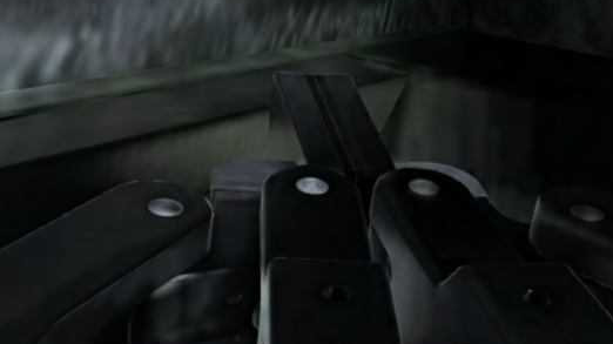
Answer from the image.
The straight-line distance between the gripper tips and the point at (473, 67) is 19 centimeters.
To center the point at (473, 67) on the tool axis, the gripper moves 8 centimeters right and 6 centimeters down.
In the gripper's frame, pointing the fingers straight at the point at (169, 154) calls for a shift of 2 centimeters left and 1 centimeter down.
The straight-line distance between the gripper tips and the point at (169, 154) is 3 centimeters.
